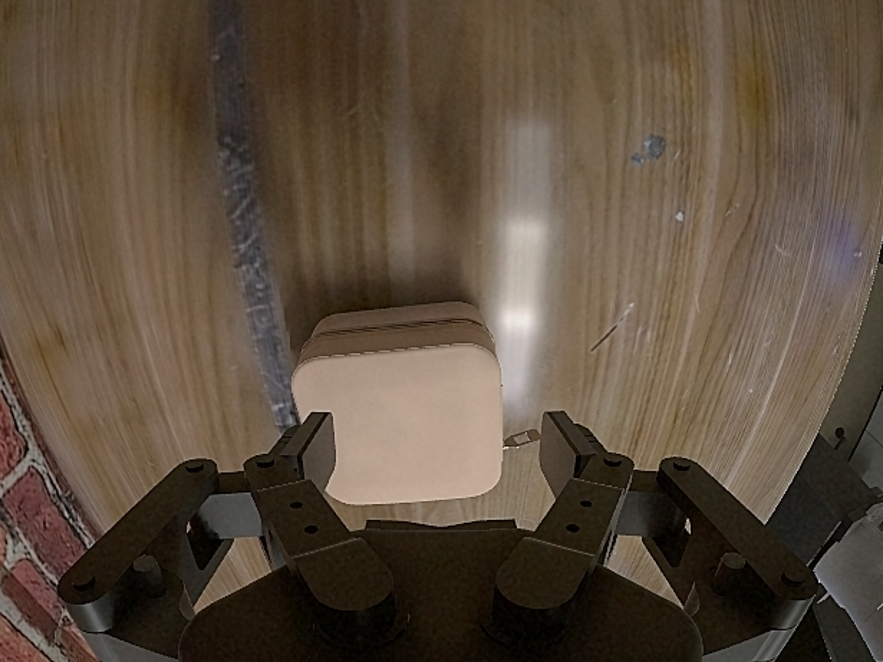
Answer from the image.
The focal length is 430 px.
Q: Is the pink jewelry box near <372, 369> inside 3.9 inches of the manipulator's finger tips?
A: Yep.
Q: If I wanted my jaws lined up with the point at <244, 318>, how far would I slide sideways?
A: 4.3 inches to the left.
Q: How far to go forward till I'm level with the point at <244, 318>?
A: Approx. 3.4 inches.
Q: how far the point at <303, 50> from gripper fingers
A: Around 7.3 inches, I'd say.
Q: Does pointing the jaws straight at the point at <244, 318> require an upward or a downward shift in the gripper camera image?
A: Up, as the camera sees it.
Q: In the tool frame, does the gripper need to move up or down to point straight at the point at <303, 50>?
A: It's up in the gripper's frame.
